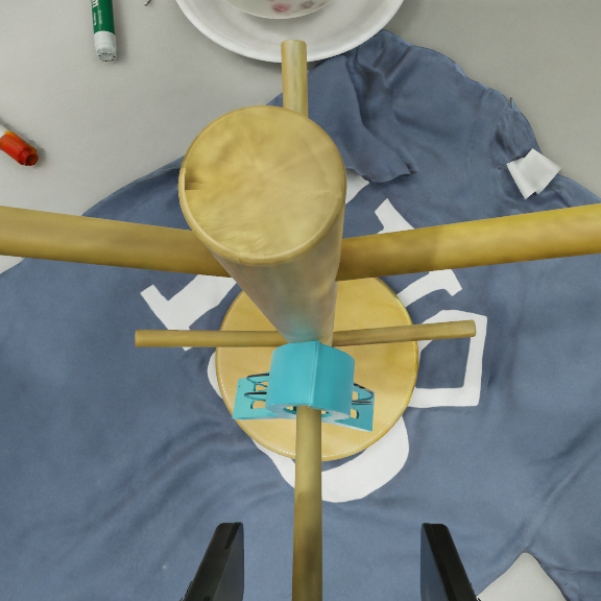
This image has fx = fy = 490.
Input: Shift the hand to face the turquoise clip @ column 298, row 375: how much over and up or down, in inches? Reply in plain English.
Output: The horizontal and vertical correction to target the turquoise clip @ column 298, row 375 is 0.5 inches to the left and 1.5 inches up.
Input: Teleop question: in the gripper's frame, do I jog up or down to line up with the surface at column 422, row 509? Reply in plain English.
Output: For pointing at the surface at column 422, row 509, the required vertical shift in gripper coordinates is down.
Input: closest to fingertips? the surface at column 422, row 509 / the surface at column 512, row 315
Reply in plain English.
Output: Between the surface at column 512, row 315 and the surface at column 422, row 509, the end-of-arm tool is nearest to the surface at column 422, row 509.
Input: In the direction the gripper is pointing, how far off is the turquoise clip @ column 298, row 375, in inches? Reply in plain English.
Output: To be level with the turquoise clip @ column 298, row 375, the gripper must still advance 1.7 inches.
